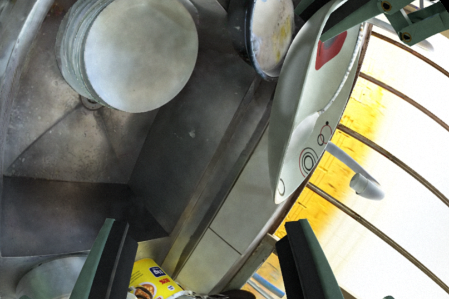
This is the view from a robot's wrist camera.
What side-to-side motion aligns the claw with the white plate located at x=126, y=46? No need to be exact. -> 16 centimetres left
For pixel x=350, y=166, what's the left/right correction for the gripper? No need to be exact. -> 27 centimetres right
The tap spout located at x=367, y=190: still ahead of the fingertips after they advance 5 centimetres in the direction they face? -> yep
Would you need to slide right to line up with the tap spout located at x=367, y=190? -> yep
